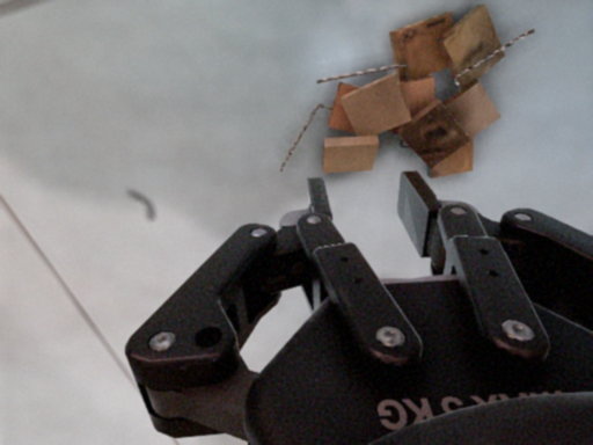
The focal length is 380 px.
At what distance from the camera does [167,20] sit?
180mm

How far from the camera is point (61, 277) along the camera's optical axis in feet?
0.832

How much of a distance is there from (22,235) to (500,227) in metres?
0.265

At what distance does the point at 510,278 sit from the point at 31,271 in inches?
11.00

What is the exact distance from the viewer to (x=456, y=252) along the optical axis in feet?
0.328

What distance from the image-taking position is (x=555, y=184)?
227 millimetres

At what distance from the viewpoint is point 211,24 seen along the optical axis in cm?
18.1

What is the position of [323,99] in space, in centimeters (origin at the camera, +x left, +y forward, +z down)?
(-1.4, 19.9, -6.5)

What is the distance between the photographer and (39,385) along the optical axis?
1.008ft

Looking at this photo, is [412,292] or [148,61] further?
[148,61]

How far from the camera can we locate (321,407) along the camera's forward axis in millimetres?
69

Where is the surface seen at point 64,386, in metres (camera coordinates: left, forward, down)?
(0.190, 0.308, 0.134)

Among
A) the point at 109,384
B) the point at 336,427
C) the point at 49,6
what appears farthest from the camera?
the point at 109,384

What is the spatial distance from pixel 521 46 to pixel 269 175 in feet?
0.477

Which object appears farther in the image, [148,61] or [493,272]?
[148,61]

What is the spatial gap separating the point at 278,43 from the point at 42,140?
0.458ft

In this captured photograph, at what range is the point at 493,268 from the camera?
0.091 metres

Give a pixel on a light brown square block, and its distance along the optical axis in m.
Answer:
[359,158], 0.203 m
